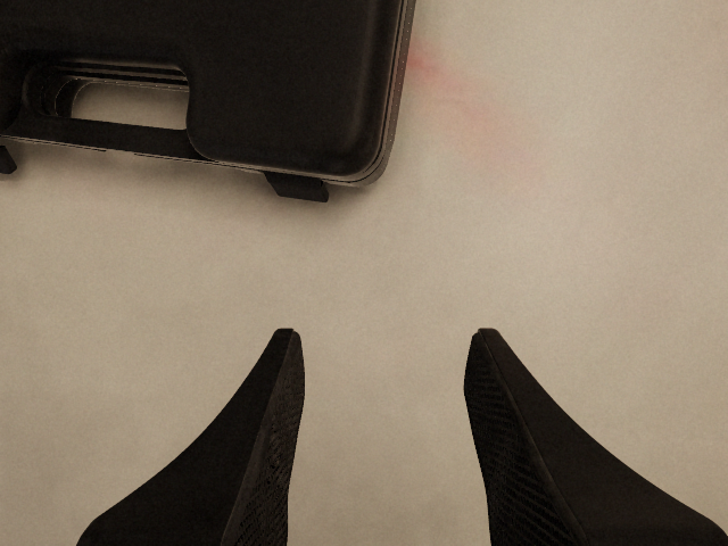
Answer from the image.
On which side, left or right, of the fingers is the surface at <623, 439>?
Right.
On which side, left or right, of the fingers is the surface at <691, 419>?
Right.
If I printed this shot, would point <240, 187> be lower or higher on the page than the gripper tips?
Higher.
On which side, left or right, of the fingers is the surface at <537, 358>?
Right.
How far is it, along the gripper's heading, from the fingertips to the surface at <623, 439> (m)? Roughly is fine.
0.05 metres.
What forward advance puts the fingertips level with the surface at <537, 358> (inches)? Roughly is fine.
3 inches.
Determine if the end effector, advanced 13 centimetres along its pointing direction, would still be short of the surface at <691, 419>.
Nope.
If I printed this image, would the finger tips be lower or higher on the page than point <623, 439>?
Higher.
